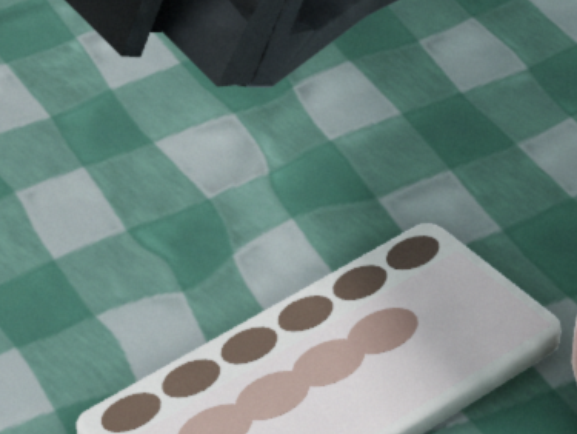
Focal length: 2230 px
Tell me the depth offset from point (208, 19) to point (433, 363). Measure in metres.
0.208
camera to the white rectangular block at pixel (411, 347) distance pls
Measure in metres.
0.750
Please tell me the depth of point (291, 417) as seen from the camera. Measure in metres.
0.726
